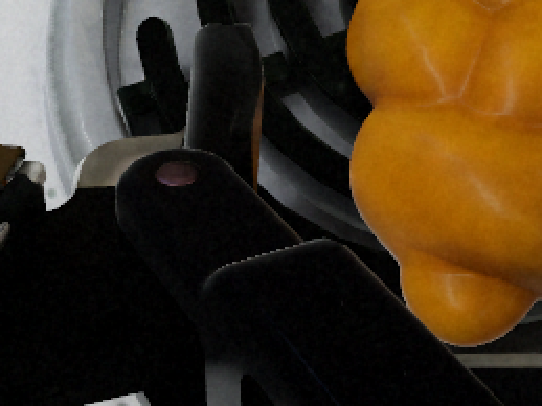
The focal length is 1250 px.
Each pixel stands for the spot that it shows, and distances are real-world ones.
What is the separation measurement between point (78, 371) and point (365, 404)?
43 millimetres

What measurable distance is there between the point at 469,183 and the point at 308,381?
0.224 feet

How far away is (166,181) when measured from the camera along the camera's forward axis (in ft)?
0.392

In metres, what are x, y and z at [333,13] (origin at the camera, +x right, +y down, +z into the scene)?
(0.010, -0.032, 0.206)

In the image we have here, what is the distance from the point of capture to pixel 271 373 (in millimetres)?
93

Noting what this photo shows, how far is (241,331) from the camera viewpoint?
0.318ft

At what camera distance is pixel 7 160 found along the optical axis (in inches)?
4.58

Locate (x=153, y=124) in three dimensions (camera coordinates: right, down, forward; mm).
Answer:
(-18, -12, 190)

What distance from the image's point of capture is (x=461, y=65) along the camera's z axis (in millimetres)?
162

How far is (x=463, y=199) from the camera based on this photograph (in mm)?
152

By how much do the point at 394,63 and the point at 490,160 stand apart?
2.1 cm

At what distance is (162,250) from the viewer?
111 mm

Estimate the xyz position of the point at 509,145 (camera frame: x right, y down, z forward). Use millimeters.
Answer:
(29, -7, 154)

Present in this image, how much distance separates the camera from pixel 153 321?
122mm

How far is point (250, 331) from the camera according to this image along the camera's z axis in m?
0.095
